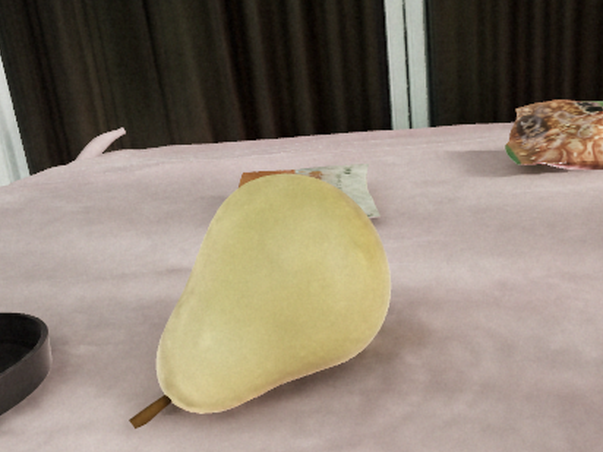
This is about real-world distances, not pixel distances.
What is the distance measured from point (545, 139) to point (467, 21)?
31.1 centimetres

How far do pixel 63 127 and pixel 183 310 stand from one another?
2.761 ft

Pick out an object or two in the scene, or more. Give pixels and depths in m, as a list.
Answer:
- yellow pear (251,325): 0.192 m

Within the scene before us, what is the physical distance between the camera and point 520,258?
0.964 feet

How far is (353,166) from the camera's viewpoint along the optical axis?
479mm

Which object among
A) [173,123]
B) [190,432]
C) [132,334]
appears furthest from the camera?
[173,123]

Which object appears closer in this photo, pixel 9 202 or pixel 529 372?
pixel 529 372

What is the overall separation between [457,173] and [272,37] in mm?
398

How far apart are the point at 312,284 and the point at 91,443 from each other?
84 mm

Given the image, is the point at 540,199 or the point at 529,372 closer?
the point at 529,372

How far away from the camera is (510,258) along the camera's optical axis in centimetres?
29.5

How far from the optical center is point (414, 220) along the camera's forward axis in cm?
37.4

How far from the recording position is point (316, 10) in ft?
2.498

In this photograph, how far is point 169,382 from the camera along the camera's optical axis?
193mm

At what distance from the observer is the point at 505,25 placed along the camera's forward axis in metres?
0.706

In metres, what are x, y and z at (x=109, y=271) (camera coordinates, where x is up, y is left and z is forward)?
(-0.026, 0.108, 0.344)

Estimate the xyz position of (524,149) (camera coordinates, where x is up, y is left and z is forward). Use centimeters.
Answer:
(5.6, -16.6, 46.1)

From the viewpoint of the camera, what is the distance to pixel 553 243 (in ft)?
1.009
